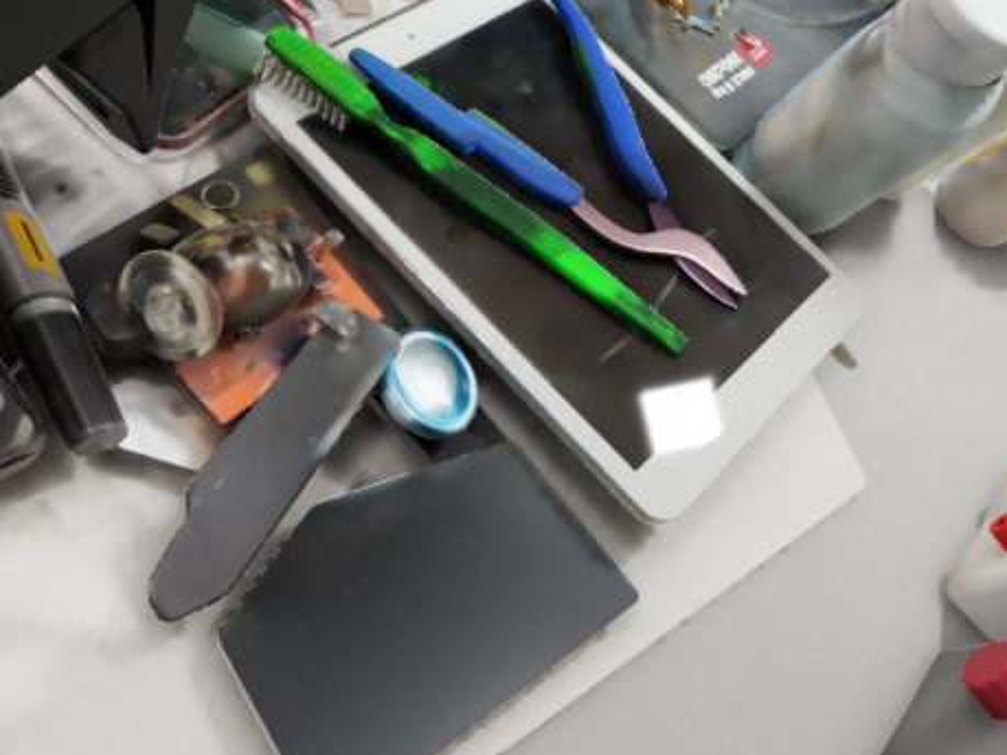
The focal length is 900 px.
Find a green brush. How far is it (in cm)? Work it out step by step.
Location: (415, 150)
Edges: (263, 45), (657, 311)
Size in pixels = √((657 − 263)² + (311 − 45)²) = 475 px
Actual size ≈ 15.7 cm
Depth = focal length × actual size ÷ size in pixels = 900 × 15.7 ÷ 475 = 29.7 cm
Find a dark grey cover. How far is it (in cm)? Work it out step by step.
Location: (433, 554)
Edges: (256, 718), (556, 493)
Size in pixels = √((556 − 256)² + (718 − 493)²) = 375 px
Actual size ≈ 10.9 cm
Depth = focal length × actual size ÷ size in pixels = 900 × 10.9 ÷ 375 = 26.2 cm
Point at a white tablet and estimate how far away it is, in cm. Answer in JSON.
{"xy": [578, 372], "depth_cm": 29.0}
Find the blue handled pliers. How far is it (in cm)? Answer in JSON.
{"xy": [479, 126], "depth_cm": 31.5}
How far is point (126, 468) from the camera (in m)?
0.26
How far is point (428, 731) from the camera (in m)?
0.25
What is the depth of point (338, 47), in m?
0.32
